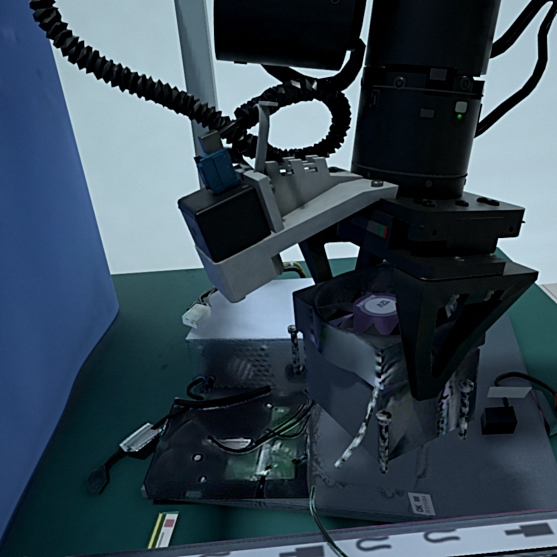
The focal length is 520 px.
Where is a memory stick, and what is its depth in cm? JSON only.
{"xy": [168, 525], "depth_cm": 44.4}
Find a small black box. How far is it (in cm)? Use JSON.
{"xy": [496, 422], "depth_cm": 48.3}
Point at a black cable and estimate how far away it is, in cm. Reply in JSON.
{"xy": [139, 440], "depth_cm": 52.2}
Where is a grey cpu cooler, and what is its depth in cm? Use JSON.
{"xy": [338, 359], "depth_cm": 27.1}
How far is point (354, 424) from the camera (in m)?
0.289
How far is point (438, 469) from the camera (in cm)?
45.8
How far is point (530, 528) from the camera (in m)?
0.222
